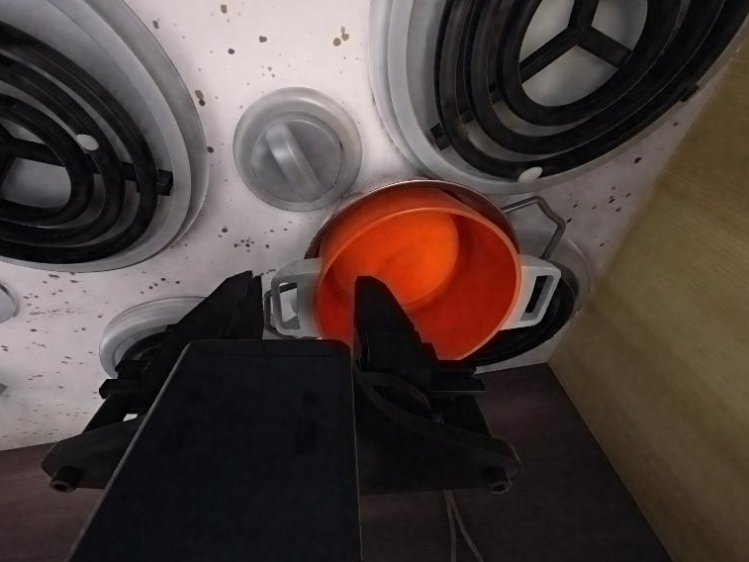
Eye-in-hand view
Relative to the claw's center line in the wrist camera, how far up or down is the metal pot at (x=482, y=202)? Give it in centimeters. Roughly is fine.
up by 3
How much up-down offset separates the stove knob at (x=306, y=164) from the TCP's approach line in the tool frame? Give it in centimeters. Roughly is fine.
up by 5
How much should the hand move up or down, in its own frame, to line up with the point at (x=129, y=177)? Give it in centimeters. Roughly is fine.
up by 4
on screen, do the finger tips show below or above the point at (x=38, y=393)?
Above
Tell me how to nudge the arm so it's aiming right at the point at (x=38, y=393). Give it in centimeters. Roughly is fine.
left by 22, down by 14
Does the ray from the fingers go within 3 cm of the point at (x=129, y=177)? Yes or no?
No
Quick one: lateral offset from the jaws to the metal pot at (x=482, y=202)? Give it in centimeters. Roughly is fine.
right by 7
